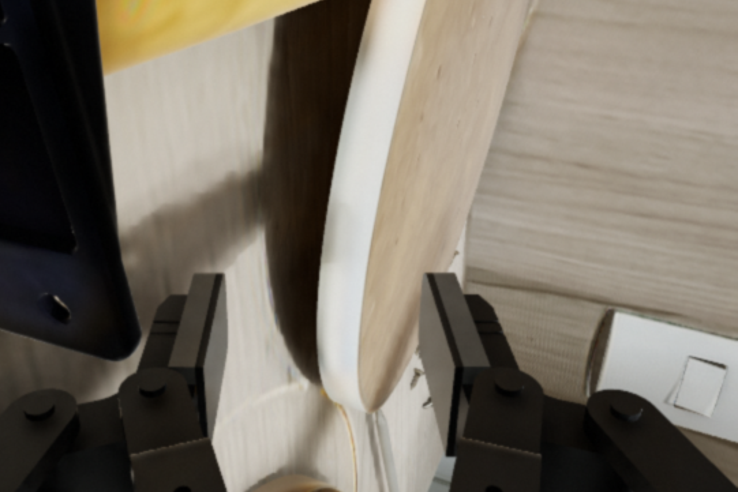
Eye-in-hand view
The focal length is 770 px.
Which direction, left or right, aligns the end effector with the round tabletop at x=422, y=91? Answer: right
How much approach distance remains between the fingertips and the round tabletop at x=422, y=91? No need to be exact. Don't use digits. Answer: six centimetres
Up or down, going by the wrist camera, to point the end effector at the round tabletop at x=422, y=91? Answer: up
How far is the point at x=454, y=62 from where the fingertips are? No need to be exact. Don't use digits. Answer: eleven centimetres
